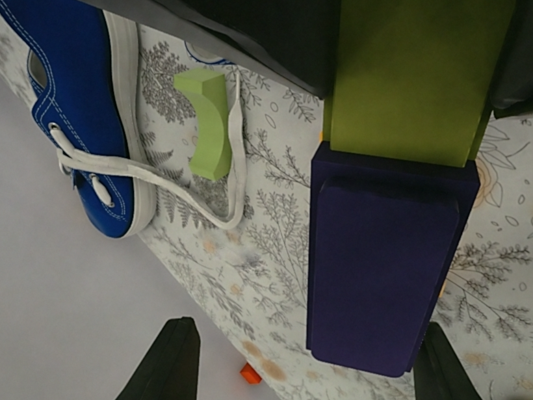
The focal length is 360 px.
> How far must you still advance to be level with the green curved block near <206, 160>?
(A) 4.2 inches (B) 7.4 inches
(B)
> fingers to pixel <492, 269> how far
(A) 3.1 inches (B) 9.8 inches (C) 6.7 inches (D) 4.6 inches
(C)
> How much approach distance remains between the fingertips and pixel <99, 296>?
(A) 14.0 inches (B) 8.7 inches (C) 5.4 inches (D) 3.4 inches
(B)
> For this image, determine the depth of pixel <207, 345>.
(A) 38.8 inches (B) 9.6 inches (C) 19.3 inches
(C)
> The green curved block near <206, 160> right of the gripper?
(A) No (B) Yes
(A)
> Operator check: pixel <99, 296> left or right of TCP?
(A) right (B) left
(B)
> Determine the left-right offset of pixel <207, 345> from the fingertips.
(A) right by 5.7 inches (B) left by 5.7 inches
(B)
